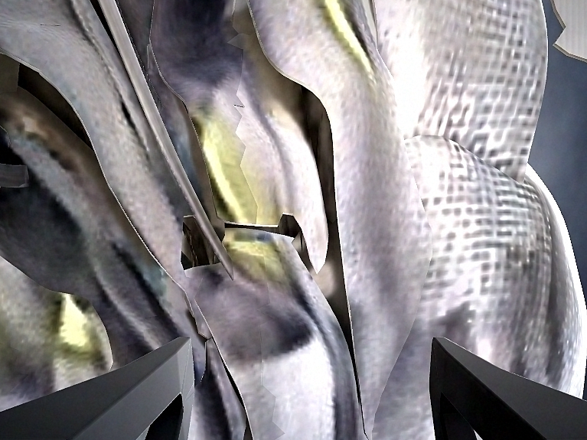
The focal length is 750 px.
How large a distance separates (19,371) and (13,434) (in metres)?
0.207

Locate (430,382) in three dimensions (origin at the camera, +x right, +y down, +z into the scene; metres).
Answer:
(0.032, 0.038, 0.172)

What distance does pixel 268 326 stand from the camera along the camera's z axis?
28.8 cm

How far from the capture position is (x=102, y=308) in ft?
0.983

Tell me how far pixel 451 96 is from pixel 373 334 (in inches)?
4.03

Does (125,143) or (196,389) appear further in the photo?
(196,389)

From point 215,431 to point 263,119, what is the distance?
0.135 meters

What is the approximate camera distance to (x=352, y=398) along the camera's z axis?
0.320 meters

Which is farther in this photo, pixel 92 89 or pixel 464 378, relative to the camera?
pixel 92 89

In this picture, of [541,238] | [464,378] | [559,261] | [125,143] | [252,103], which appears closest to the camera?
[464,378]

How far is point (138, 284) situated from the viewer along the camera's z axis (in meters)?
0.316

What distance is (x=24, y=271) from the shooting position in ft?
0.945

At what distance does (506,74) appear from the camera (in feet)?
0.893

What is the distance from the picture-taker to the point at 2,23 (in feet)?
0.708

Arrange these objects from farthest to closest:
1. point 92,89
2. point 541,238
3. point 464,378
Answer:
point 541,238, point 92,89, point 464,378

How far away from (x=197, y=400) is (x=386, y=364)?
0.258ft

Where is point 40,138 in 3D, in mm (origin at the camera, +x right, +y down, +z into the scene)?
(-91, -29, 274)

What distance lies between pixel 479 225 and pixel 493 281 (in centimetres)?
2.2

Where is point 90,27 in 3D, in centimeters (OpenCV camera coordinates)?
(-6.5, -6.2, 24.1)

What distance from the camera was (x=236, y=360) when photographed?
0.941 feet

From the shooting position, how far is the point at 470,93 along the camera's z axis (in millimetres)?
276

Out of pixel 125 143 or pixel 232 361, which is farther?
pixel 232 361

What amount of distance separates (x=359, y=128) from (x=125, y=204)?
88 mm
